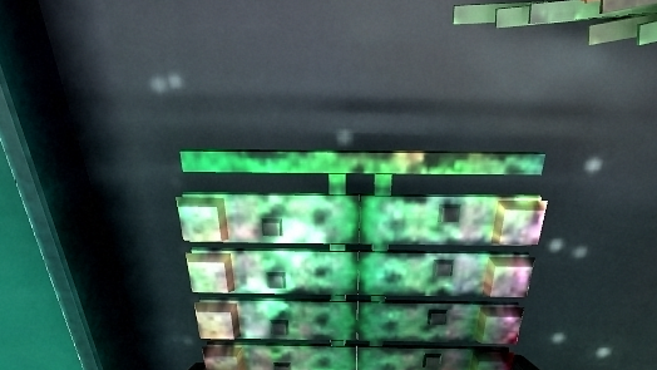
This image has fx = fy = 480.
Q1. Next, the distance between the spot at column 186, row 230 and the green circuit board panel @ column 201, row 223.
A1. 0.003m or so.

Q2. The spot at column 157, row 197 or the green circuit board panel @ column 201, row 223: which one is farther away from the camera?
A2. That would be the spot at column 157, row 197.

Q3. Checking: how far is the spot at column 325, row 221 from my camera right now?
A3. Maybe 0.087m.

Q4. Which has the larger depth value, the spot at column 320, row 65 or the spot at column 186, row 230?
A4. The spot at column 320, row 65 is further away.

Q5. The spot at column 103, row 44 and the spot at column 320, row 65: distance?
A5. Around 0.051m, point to point.

